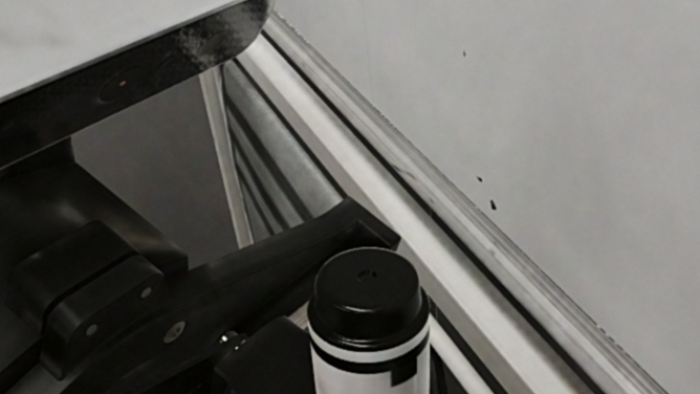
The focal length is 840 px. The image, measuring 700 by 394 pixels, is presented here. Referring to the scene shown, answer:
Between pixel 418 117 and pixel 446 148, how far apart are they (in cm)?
2.7

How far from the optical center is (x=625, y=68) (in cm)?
21.7

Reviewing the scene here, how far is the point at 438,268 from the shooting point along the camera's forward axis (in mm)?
389

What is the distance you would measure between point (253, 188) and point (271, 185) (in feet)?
0.252

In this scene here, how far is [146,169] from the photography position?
93.4cm

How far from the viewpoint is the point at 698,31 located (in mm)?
187

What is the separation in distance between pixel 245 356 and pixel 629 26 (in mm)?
126

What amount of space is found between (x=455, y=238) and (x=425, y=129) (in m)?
0.711

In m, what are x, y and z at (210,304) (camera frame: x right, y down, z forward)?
(-0.029, 0.023, 0.179)

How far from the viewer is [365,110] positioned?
1.404 feet

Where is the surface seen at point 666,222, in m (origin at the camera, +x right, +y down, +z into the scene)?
(0.084, 0.007, 0.216)

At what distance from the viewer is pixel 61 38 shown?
0.414ft

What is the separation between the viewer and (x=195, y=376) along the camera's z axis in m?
0.170

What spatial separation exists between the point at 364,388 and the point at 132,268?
0.221ft

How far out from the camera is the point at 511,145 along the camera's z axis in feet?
0.948

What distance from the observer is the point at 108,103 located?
0.145 metres

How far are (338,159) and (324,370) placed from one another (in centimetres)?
38.5

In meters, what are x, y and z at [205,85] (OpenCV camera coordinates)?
(-0.130, -0.101, 0.799)
